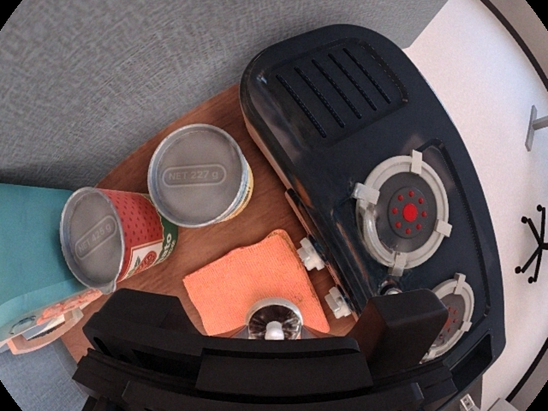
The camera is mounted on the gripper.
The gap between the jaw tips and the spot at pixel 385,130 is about 16 centimeters.
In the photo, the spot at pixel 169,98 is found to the left of the gripper.
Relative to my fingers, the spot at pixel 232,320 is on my left.
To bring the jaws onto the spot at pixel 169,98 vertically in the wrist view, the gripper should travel 16 centimeters up.
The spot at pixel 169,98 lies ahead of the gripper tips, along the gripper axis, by 8 centimeters.
